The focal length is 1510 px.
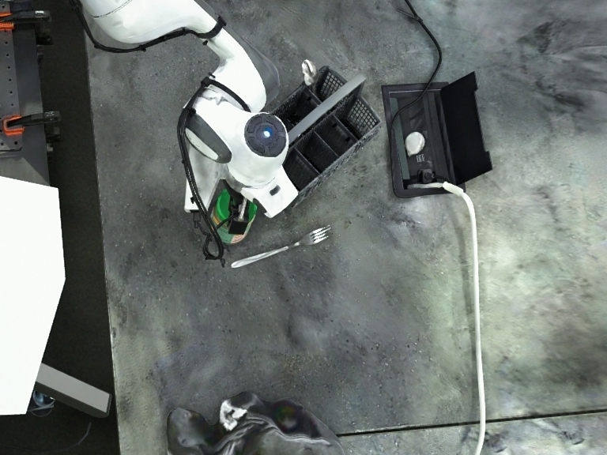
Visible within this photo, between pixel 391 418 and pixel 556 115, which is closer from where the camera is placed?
pixel 391 418

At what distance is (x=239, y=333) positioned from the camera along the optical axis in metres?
2.724

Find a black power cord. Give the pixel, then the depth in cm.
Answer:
(424, 26), 296.2 cm

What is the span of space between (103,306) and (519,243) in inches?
48.01

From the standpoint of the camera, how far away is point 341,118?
288.4cm

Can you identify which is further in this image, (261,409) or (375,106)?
(375,106)

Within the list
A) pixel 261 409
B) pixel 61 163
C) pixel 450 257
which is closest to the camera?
pixel 261 409

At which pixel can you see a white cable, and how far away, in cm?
(454, 190), 285.2 cm

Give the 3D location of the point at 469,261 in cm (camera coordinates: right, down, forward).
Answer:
(31.1, 6.3, 284.1)

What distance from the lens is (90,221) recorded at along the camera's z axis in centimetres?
373.9

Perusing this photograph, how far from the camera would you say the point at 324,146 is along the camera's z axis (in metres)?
2.751

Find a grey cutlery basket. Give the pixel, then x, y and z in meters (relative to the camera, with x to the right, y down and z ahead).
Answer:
(331,154), at (0.051, -0.133, 2.754)

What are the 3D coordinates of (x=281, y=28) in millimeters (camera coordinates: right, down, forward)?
(-42, -386, 2922)

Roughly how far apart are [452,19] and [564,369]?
72.5cm

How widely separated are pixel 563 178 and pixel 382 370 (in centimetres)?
53.6

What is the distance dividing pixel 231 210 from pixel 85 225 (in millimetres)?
1229

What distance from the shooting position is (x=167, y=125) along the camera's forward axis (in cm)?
282.2

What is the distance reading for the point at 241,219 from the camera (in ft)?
8.123

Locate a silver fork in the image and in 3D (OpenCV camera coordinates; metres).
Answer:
[307,237], at (0.007, 0.018, 2.798)

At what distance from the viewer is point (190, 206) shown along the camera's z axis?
2.462m

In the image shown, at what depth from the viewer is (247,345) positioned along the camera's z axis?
272.0 centimetres
